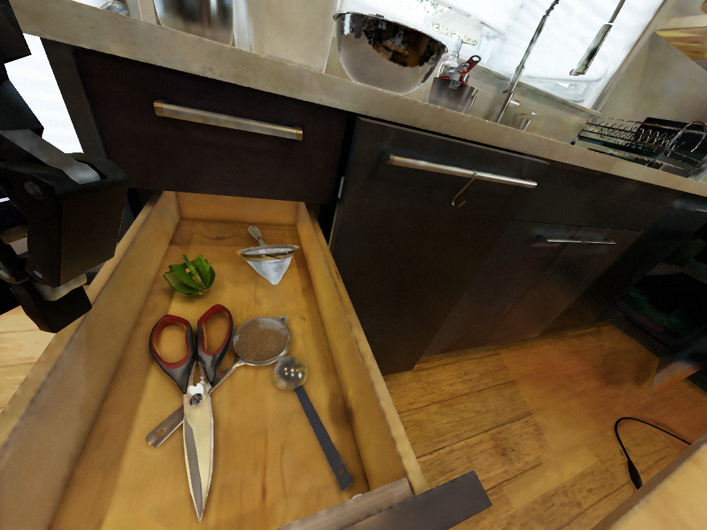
Weighing the door at [575, 259] against the steel mixing bowl at [366, 57] for camera distance, the nearer is the steel mixing bowl.
Weighing the spot at pixel [222, 297] against the dish rack at [692, 152] for camera distance, the nearer is the spot at pixel [222, 297].
Weighing the spot at pixel [143, 475] against the strainer at [267, 344] for camera distance, the nearer is the spot at pixel [143, 475].
Weighing the spot at pixel [5, 168] against the spot at pixel [480, 263] for camera distance, the nearer is the spot at pixel [5, 168].
Weighing the spot at pixel [18, 413] against the spot at pixel [441, 324] for camera distance, the nearer is the spot at pixel [18, 413].
The scene depth at the spot at pixel [233, 270] is 43 cm.
Measured in 3D, the distance from the door at [575, 259] to the dish rack at [692, 152] is 81 cm.
Measured in 3D, the distance from the strainer at [267, 344] to the spot at pixel [5, 168] is 27 cm.
